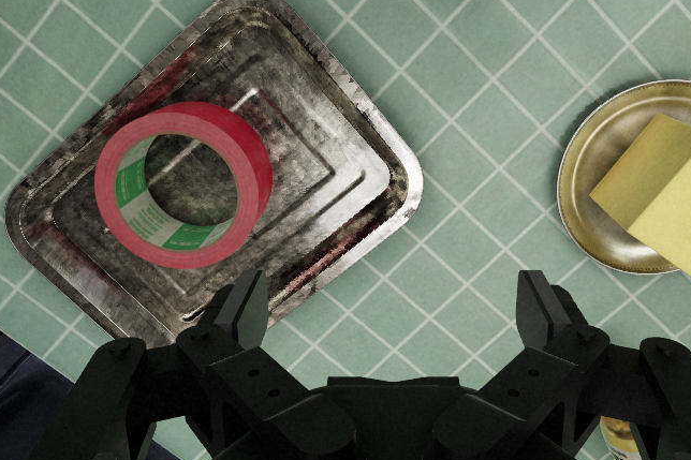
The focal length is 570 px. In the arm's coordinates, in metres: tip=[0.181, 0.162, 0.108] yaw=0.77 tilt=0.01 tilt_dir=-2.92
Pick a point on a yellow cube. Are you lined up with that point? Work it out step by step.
Yellow cube: at (675, 179)
Spot straight below the gripper: (392, 156)
Offset right in the picture ≈ 0.160 m
Offset up in the picture ≈ 0.002 m
Picture right, in the arm's axes = (cos(yaw), sin(yaw)) = (cos(0.77), sin(0.77)) = (0.718, 0.696)
Picture up, in the arm's axes = (-sin(yaw), cos(yaw)) = (-0.696, 0.718)
Move = offset right × picture right + offset up × picture up = 0.160 × (0.718, 0.696) + 0.002 × (-0.696, 0.718) = (0.113, 0.113) m
Goal = tip + move = (0.181, 0.162) + (0.113, 0.113) = (0.294, 0.275) m
Distance to move = √(0.113² + 0.113²) = 0.160 m
Lined up (within 0.02 m)? 0.160 ≥ 0.02, so no
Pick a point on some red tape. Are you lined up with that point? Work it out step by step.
Red tape: at (122, 210)
Spot straight below the gripper: (392, 156)
Offset right in the picture ≈ -0.169 m
Offset up in the picture ≈ -0.029 m
Picture right, in the arm's axes = (cos(yaw), sin(yaw)) = (cos(0.77), sin(0.77)) = (0.718, 0.696)
Picture up, in the arm's axes = (-sin(yaw), cos(yaw)) = (-0.696, 0.718)
Move = offset right × picture right + offset up × picture up = -0.169 × (0.718, 0.696) + (-0.029) × (-0.696, 0.718) = (-0.101, -0.138) m
Goal = tip + move = (0.181, 0.162) + (-0.101, -0.138) = (0.080, 0.024) m
Distance to move = √((-0.101)² + (-0.138)²) = 0.171 m
Lined up (within 0.02 m)? 0.171 ≥ 0.02, so no
